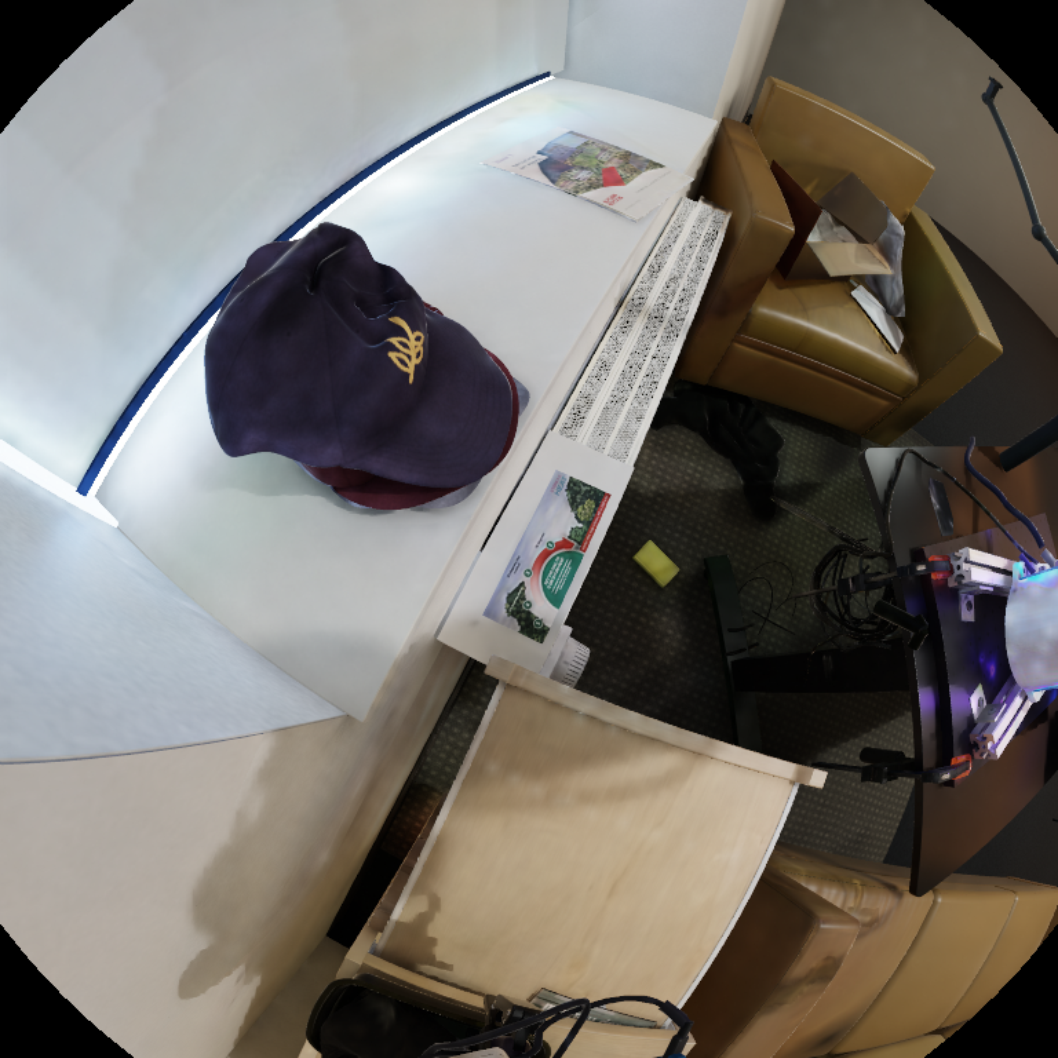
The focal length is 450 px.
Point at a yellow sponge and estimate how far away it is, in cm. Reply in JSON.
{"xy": [650, 562], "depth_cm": 115.0}
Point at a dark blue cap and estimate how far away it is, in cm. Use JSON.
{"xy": [372, 380], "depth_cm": 27.1}
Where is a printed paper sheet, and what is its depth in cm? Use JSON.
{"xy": [555, 149], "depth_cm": 57.2}
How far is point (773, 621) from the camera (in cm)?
113.1
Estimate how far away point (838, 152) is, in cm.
77.9
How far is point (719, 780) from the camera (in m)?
0.381
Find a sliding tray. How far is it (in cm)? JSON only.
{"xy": [661, 820], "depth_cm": 36.8}
